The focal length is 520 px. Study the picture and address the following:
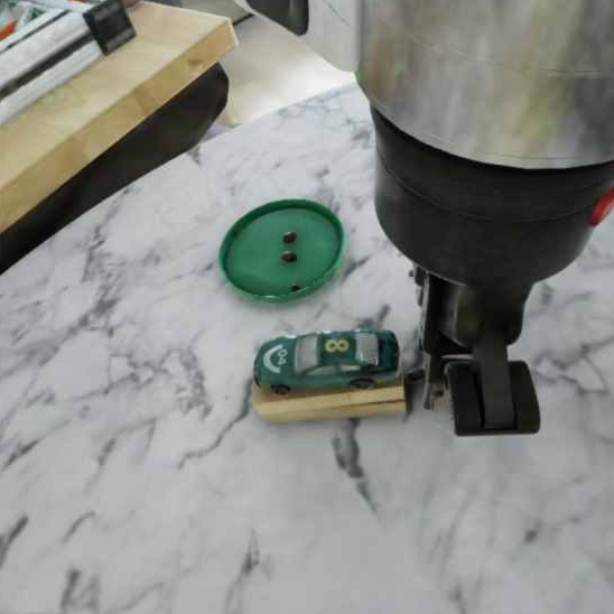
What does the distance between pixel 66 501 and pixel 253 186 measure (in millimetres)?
237

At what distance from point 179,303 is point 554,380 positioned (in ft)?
0.75

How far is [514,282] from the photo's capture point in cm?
15.1

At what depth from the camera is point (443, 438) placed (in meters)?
0.26

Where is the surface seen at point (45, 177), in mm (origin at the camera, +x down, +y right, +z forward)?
(-97, -193, 393)

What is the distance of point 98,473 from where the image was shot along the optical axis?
0.963 ft

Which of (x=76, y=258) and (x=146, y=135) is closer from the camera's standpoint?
(x=76, y=258)

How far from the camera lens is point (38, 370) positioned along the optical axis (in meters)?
0.34

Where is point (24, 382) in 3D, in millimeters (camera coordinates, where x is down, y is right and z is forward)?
(45, -173, 337)

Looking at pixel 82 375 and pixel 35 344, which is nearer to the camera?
pixel 82 375

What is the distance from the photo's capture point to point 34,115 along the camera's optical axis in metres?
0.42

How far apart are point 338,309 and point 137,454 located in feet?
0.45

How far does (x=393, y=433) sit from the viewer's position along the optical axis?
270mm

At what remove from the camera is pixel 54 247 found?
15.88 inches

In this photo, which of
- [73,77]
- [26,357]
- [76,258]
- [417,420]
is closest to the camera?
[417,420]

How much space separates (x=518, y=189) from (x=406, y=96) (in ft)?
0.12

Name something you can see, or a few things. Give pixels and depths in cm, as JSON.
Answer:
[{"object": "green lid", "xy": [264, 264], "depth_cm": 34.7}, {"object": "light wooden block", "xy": [298, 398], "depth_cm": 25.9}, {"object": "tan block", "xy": [382, 409], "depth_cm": 26.9}, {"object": "toy car", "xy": [354, 361], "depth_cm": 24.4}]

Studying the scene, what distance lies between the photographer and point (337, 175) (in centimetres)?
38.6
